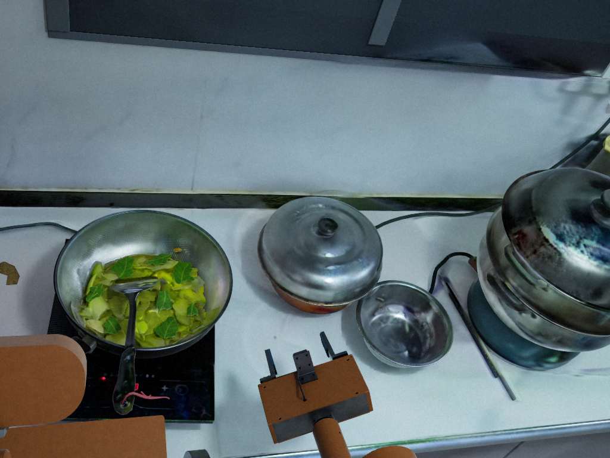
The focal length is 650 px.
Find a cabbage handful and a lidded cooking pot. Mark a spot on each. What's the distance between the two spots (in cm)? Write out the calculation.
Cabbage handful: pixel (119, 305), depth: about 116.6 cm
Lidded cooking pot: pixel (300, 241), depth: about 129.1 cm
Offset across the image: about 34.2 cm
Depth offset = 129.1 - 116.6 = 12.5 cm
Straight-line distance = sqrt(offset across the image^2 + depth offset^2) = sqrt(34.2^2 + 12.5^2) = 36.4 cm
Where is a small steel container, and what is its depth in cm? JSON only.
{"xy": [404, 322], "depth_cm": 140.6}
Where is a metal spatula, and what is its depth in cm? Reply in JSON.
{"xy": [124, 380], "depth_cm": 98.6}
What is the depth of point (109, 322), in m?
1.135
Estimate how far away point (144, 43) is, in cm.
113.8
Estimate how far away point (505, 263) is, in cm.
125.3
